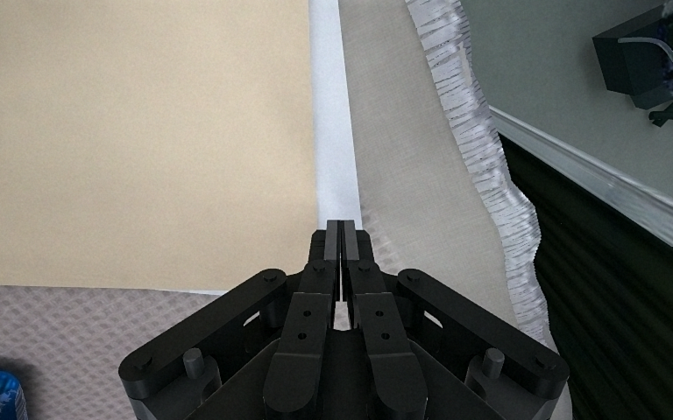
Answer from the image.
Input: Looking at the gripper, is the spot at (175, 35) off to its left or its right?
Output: left
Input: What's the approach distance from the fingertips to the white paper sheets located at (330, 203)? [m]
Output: 0.030 metres
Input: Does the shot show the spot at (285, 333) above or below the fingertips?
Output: below
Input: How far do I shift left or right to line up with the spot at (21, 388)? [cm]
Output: 24.6 centimetres to the left
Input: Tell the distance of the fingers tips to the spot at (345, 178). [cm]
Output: 3.8 centimetres
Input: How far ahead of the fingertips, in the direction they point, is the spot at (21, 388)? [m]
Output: 0.033 metres
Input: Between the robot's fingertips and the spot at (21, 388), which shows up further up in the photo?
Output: the robot's fingertips
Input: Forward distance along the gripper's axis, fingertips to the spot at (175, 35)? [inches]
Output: 1.1 inches
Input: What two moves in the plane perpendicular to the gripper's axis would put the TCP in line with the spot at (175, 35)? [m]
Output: 0.074 metres to the left / 0.092 metres up
